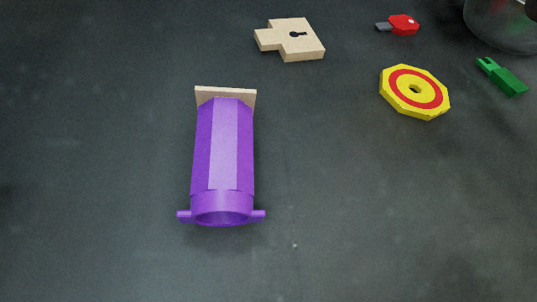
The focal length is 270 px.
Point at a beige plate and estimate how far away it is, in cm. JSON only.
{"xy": [297, 35], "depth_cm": 24.1}
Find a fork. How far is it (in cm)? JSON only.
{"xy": [494, 75], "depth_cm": 25.7}
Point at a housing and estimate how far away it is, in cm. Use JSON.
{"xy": [223, 201], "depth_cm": 12.4}
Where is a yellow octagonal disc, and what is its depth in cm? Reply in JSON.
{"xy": [418, 105], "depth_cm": 21.8}
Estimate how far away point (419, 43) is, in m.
0.281
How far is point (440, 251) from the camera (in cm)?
16.0
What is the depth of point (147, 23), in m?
0.237
